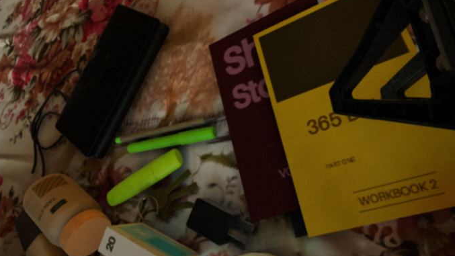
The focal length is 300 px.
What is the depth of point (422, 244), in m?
0.234
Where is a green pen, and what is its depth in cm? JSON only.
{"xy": [142, 145], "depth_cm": 34.1}
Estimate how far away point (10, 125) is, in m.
0.507
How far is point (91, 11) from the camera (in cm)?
47.4
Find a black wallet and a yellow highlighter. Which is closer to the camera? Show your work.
Black wallet: pixel (93, 101), depth ≈ 37.5 cm
Yellow highlighter: pixel (146, 179), depth ≈ 32.3 cm
Comparison: 32.3 < 37.5
Closer: yellow highlighter
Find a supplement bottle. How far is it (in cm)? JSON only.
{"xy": [69, 201], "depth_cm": 32.4}
